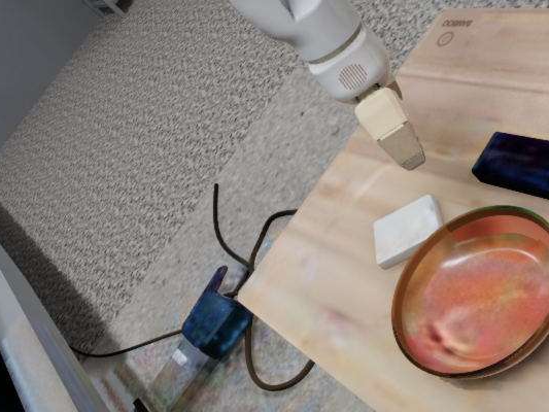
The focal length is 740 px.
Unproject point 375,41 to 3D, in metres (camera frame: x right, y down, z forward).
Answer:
(0.111, -0.181, 0.813)

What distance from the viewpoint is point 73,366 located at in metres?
1.656

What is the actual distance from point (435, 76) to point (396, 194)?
220 millimetres

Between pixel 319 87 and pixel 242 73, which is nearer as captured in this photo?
pixel 319 87

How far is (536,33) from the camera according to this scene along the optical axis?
1.032 meters

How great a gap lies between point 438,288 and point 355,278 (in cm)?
15.5

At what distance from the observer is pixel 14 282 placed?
2.071 metres

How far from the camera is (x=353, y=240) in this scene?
105.1 cm

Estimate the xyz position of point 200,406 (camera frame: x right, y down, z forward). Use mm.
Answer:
(-184, 497, 1835)

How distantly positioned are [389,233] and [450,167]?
124 millimetres

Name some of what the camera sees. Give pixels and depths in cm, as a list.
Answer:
- black rectangular block (505, 157): 89.9 cm
- orange bowl (495, 314): 79.8 cm

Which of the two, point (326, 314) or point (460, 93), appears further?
point (460, 93)

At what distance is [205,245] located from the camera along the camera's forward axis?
7.427 ft

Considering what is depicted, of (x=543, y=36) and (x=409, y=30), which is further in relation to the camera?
(x=409, y=30)

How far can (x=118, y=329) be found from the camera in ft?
7.675

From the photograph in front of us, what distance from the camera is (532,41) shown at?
102.8 cm

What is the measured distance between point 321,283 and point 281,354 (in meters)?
0.732

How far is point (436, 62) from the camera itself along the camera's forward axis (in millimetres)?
1159
